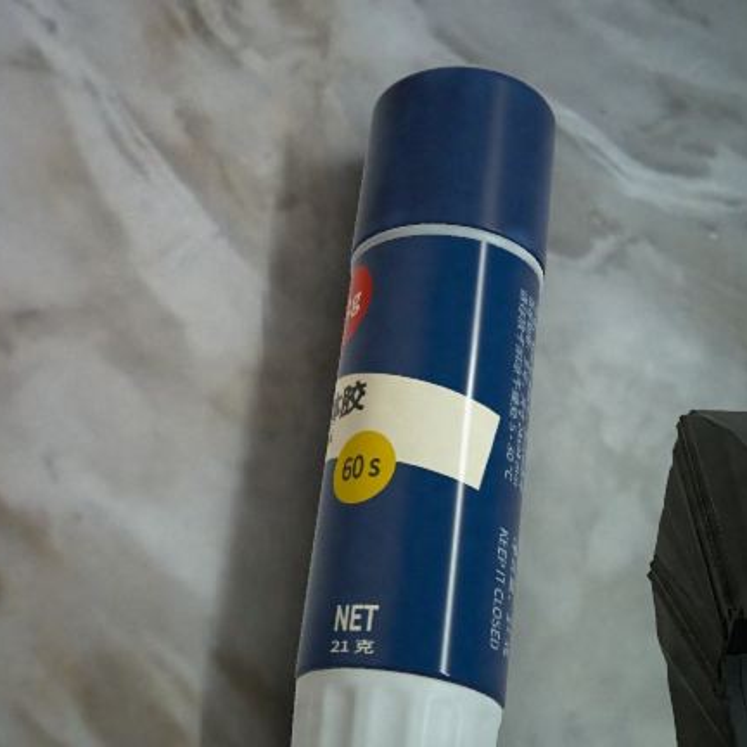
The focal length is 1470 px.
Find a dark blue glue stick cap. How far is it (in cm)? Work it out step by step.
Pixel: (476, 156)
Opposite edges: (366, 156), (553, 179)
Size in pixels = √((553 - 366)² + (179 - 156)²) = 188 px
Physical size ≈ 2.5 cm
Depth = focal length · physical size / size in pixels = 1470 · 2.5 / 188 = 19.5 cm
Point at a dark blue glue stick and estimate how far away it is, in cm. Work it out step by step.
Pixel: (363, 642)
Opposite edges: (323, 481), (522, 498)
Size in pixels = √((522 - 323)² + (498 - 481)²) = 200 px
Physical size ≈ 2.4 cm
Depth = focal length · physical size / size in pixels = 1470 · 2.4 / 200 = 17.6 cm
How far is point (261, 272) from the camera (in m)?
0.209
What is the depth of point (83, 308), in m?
0.202
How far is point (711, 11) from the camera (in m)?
0.243
